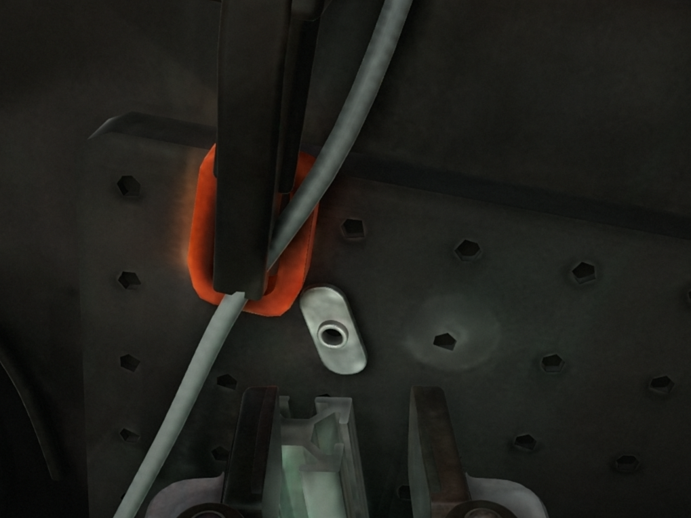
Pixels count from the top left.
- How far off is the spot at [636, 514] from whoever took this picture in mm? Leave out the unit.
= 211
- Could you estimate how far the spot at [623, 387] is from the camera in mm? Leave out the unit.
= 192
- Depth reading at the slot nut at [329, 311] in mm? Leave out the unit.
= 189
- Please compare the spot at [340, 374] and the spot at [601, 97] and say which is nearer to the camera.
= spot at [601, 97]
- From where this photo was taken, how far away is the spot at [43, 375] in mm? Leave out the unit.
= 233
- Could you tell me how far apart the slot nut at [329, 311] and the spot at [346, 331] really are in mm? Leave out the unit.
= 6
- Tell me the distance from the camera to the spot at [346, 331]. (in mm) Leave out the unit.
= 190
